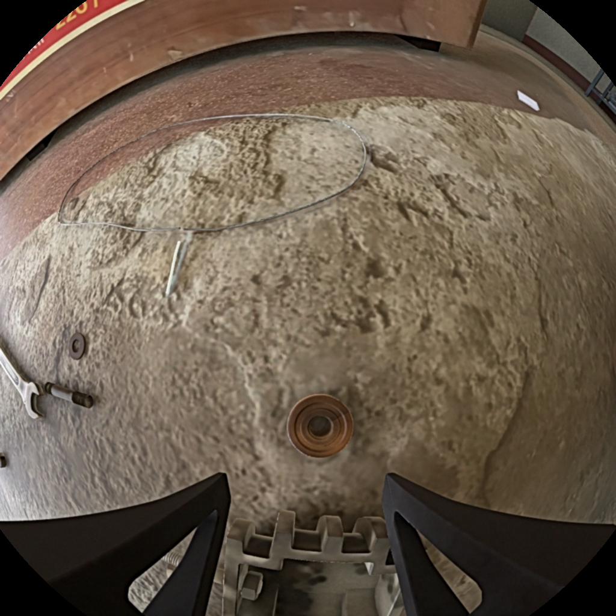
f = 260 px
1. If I'm looking through this camera, how far away is the silver combination wrench, in cm?
13.2 cm.
2. In the direction the gripper is pointing, how far off is the brown round spacer, in cm?
4.3 cm.
3. How big is the gap between the gripper tips and the stud bolt at <57, 389>, in cm?
21.2 cm.
4. fingertips—point <367, 534> distance, in cm?
6.0 cm.
